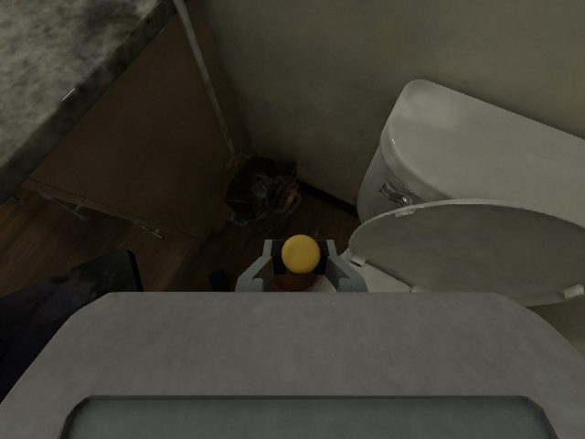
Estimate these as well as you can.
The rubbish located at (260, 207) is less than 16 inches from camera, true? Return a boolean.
false

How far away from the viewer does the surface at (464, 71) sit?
around 14 inches

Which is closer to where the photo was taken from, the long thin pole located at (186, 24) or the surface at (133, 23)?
the surface at (133, 23)

